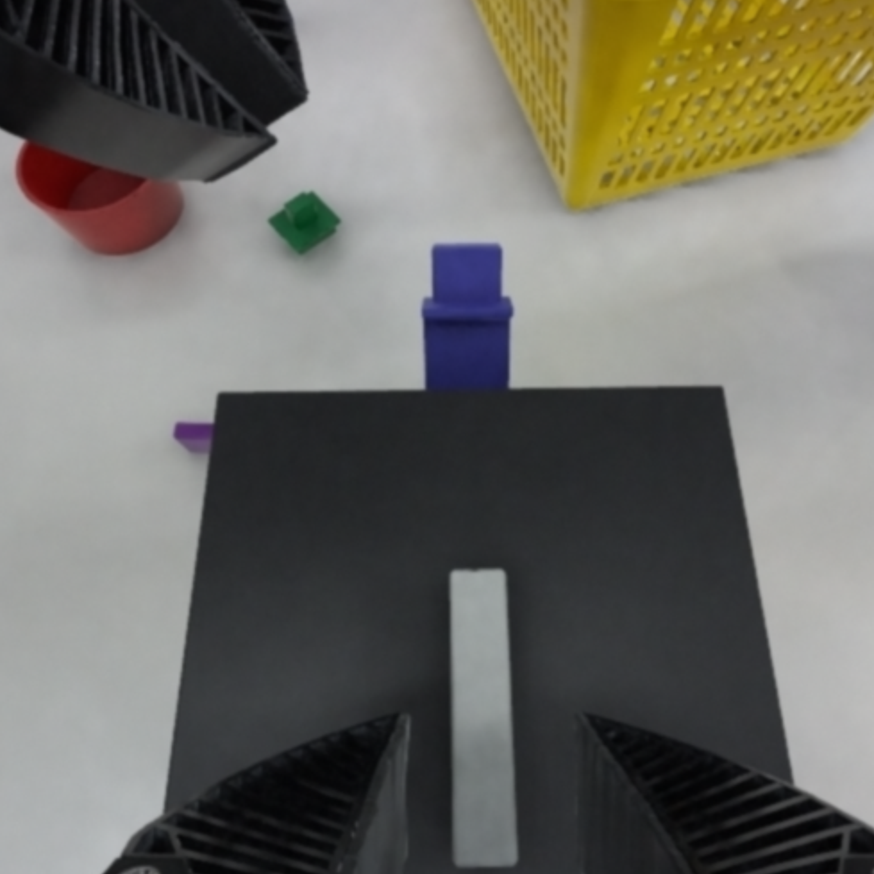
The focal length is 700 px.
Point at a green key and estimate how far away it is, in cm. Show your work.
Pixel: (320, 222)
Opposite edges: (284, 241), (325, 204)
Apparent size = √((325 - 284)² + (241 - 204)²) = 55 px
True size ≈ 3.3 cm
Depth = focal length · true size / apparent size = 700 · 3.3 / 55 = 42.0 cm
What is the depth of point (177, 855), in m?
0.08
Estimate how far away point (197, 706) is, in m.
0.16
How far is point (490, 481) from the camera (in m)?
0.18
